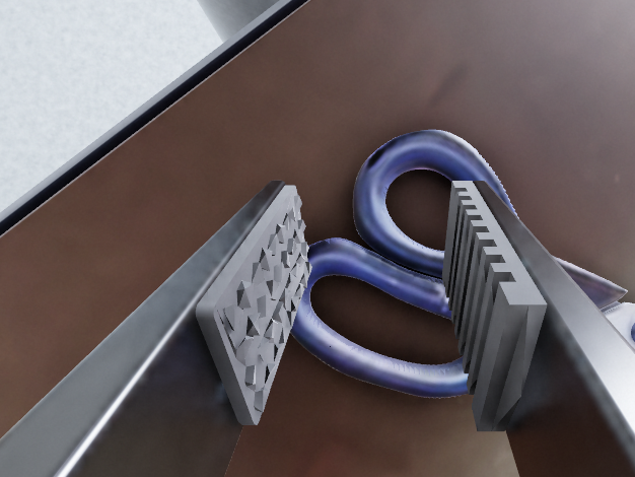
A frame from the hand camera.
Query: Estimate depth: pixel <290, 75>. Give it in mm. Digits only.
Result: 110
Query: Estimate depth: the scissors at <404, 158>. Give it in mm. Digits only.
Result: 96
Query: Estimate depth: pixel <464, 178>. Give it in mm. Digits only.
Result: 94
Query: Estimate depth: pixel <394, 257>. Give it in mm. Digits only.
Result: 97
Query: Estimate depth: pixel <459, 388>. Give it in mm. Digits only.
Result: 92
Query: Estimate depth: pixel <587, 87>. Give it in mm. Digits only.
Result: 99
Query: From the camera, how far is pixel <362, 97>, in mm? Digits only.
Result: 107
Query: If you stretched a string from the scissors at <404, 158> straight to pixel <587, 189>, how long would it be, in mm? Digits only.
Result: 69
